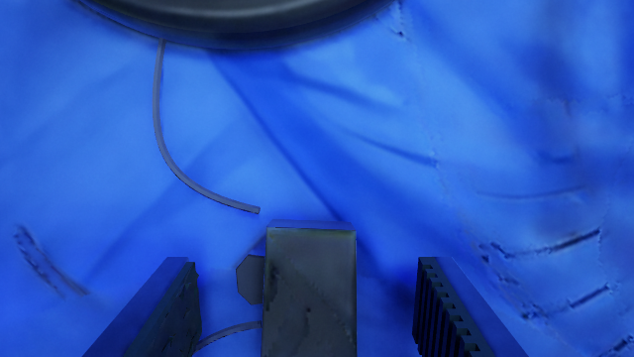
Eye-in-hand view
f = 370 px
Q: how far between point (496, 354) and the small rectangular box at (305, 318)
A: 5.0cm.
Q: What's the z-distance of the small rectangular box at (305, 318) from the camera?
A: 10.1cm.
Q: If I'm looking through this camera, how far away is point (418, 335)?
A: 10.0cm.
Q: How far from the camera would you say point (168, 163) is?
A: 11.4cm.
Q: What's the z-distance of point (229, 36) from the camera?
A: 10.5cm.
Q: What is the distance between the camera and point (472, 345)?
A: 6.7cm.
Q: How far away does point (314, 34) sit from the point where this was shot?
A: 11.1cm.
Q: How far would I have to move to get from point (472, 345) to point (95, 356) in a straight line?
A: 6.6cm.
